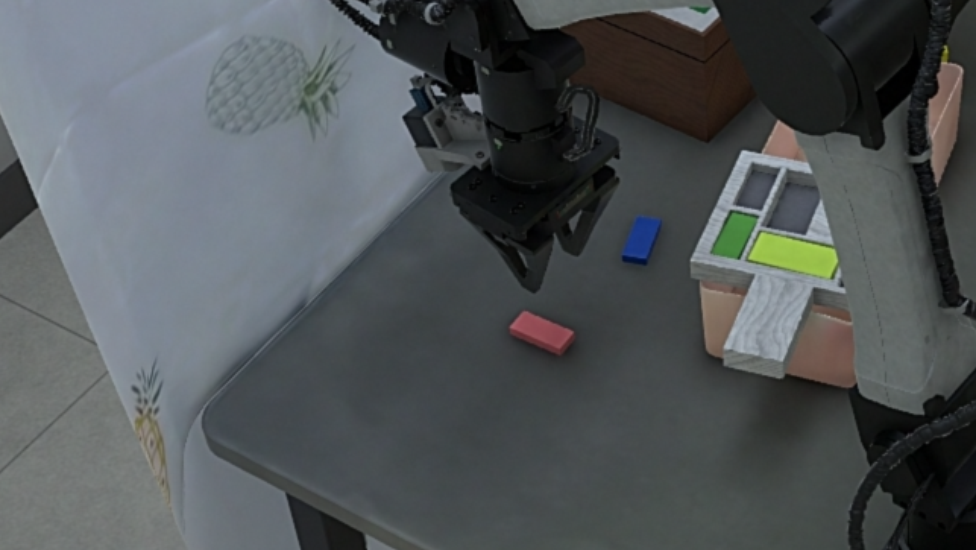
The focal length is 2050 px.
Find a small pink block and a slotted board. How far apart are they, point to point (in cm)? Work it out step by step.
Small pink block: at (528, 330), depth ≈ 145.0 cm
Slotted board: at (765, 324), depth ≈ 133.2 cm
Offset across the image ≈ 15.8 cm
Depth offset = 145.0 - 133.2 = 11.8 cm
Distance = √(offset across the image² + depth offset²) = √(15.8² + 11.8²) = 19.7 cm
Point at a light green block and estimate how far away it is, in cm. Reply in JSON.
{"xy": [767, 252], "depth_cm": 138.1}
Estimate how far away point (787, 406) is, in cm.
139.3
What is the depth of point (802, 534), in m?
1.314
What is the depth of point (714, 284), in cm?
142.0
